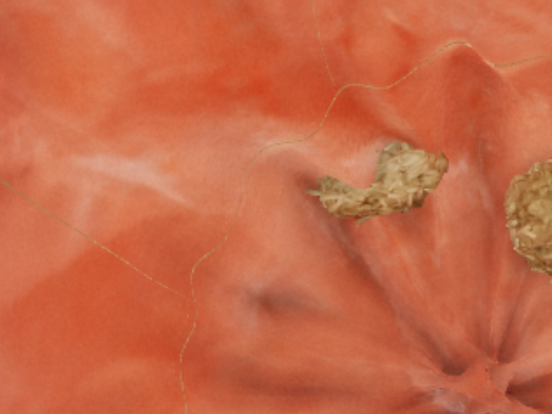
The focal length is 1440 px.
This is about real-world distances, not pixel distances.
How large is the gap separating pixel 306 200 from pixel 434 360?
63mm

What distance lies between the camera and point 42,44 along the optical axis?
0.984ft

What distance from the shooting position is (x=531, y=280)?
43.2cm

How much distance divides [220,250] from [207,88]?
59mm

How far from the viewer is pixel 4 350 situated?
0.304 metres

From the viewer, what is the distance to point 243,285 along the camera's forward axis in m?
0.420

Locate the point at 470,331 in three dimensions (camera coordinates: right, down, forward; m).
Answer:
(0.059, 0.038, 0.432)

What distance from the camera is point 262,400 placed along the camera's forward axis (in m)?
0.406

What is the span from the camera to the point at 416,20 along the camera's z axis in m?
0.366

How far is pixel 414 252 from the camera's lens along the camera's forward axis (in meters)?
0.430

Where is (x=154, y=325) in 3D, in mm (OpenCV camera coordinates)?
(-30, 30, 365)

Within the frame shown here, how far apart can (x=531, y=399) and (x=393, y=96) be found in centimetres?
10.5

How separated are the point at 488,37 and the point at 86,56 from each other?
4.62 inches

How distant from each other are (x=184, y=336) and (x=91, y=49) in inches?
3.95

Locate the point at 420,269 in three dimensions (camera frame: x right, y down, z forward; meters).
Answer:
(0.043, 0.019, 0.428)

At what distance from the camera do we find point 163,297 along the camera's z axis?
36.9cm

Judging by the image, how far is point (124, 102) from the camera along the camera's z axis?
32.0cm
